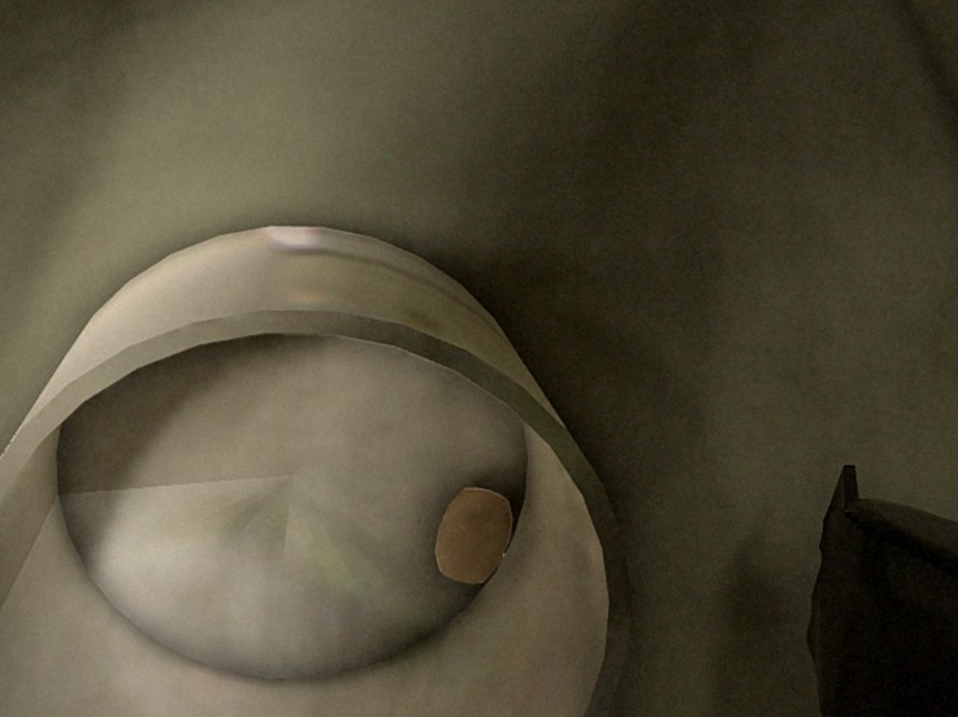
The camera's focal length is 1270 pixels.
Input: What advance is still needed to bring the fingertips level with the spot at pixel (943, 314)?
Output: 24 mm
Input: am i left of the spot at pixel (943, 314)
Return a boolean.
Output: True
